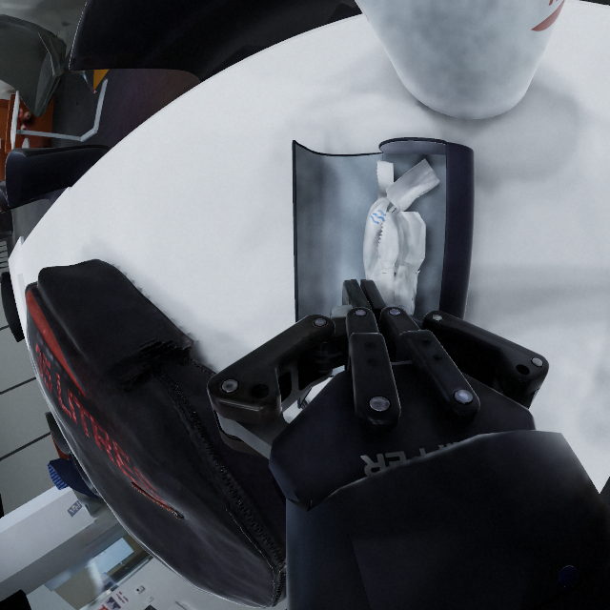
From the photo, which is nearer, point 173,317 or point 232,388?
point 232,388

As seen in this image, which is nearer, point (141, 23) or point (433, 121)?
point (433, 121)

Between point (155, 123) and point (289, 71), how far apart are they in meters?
0.173

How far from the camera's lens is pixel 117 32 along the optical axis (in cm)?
29.3

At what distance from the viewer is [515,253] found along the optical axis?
0.151 m

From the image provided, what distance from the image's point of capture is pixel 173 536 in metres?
0.229

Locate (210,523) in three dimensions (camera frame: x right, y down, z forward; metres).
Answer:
(-0.074, 0.170, 0.183)

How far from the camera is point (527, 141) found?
12.7 centimetres

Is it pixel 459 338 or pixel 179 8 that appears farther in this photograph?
pixel 179 8

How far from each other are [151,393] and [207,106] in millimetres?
261

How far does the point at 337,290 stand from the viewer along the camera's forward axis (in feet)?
0.688

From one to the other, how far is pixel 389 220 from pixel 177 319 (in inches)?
10.01

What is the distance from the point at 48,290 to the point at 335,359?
36.4cm

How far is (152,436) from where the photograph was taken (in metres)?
0.185

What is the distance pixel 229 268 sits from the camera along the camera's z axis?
0.261 meters

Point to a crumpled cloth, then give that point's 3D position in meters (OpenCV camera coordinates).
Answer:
(394, 230), at (0.053, -0.044, 0.170)

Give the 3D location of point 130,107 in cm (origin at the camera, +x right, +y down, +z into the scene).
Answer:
(-105.7, -119.5, 132.9)

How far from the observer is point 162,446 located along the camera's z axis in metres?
0.181
